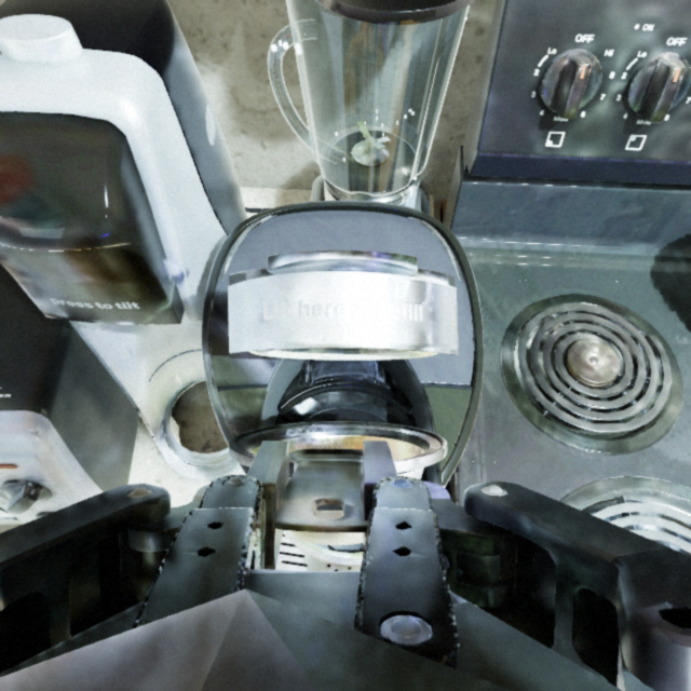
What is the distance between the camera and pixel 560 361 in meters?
0.58

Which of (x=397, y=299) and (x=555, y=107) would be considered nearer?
(x=397, y=299)

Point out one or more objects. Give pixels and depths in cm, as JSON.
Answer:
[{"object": "stove knob", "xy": [655, 91], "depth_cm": 45.8}, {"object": "blender jar", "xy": [382, 157], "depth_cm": 49.7}]

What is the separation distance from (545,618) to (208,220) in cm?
29.9

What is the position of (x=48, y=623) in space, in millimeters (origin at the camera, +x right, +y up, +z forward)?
(-50, -47, 93)

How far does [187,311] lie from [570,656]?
29.7cm

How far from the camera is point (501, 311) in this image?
62.2 cm

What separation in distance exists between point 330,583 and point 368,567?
0.01 metres

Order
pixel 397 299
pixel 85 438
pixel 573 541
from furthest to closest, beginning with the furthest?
pixel 85 438 → pixel 397 299 → pixel 573 541

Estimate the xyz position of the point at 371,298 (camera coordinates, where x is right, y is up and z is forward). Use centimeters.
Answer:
(0.9, 1.6, 19.2)

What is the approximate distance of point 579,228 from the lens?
635mm

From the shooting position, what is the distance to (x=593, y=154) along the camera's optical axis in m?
0.52

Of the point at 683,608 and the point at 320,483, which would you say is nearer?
the point at 683,608

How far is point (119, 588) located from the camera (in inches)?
4.63

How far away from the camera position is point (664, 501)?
52.6 centimetres

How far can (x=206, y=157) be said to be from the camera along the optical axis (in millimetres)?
337

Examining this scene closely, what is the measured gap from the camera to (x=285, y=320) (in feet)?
0.64

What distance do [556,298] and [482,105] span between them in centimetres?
23.2
